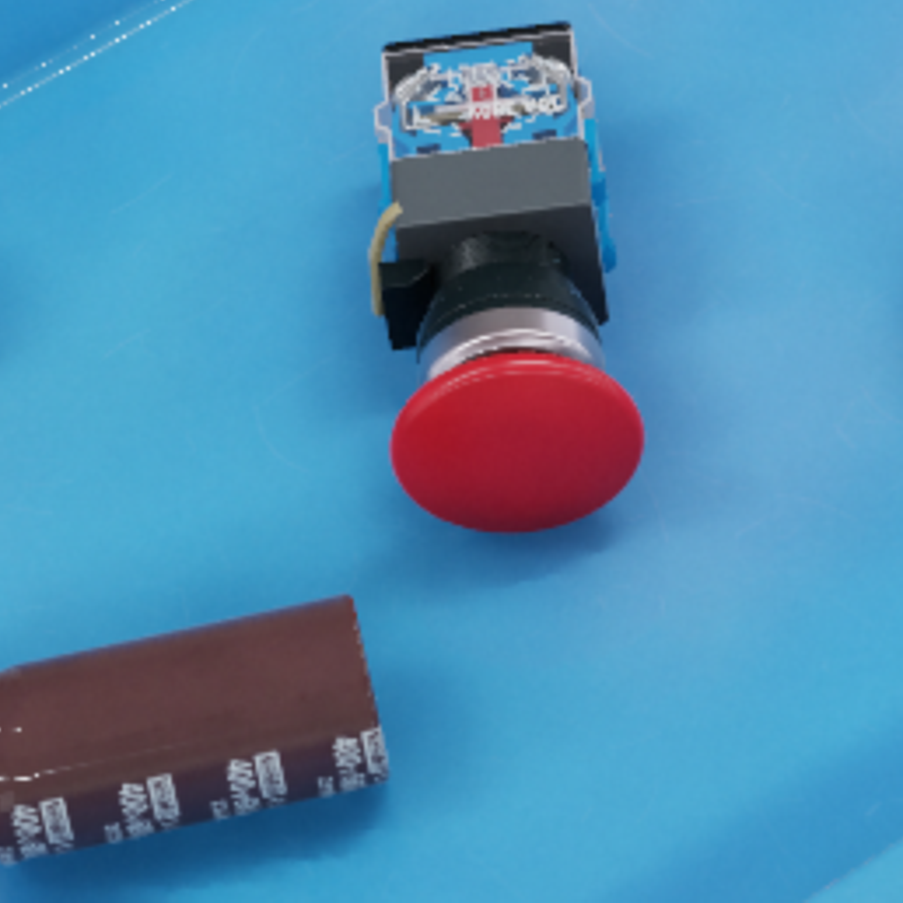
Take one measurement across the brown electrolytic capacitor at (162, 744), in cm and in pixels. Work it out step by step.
Physical size ≈ 3.0 cm
Edge pixels: (140, 637), (181, 829)
Size in pixels = sqrt((181 - 140)^2 + (829 - 637)^2) = 196 px
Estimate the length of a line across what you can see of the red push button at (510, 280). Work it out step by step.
Physical size ≈ 4.0 cm
Edge pixels: (371, 298), (615, 268)
Size in pixels = sqrt((615 - 371)^2 + (298 - 268)^2) = 246 px
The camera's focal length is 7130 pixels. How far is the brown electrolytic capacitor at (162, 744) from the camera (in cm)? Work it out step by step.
Distance = focal length * physical size / size in pixels = 7130 * 3.0 / 196 = 109.1 cm
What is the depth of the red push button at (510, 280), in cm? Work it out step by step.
Distance = focal length * physical size / size in pixels = 7130 * 4.0 / 246 = 115.9 cm
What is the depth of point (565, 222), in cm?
111.4
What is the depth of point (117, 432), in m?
1.131
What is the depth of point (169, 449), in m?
1.128
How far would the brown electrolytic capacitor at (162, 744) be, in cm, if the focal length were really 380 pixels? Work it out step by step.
Distance = focal length * physical size / size in pixels = 380 * 3.0 / 196 = 5.8 cm
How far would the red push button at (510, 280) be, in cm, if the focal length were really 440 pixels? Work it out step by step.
Distance = focal length * physical size / size in pixels = 440 * 4.0 / 246 = 7.2 cm
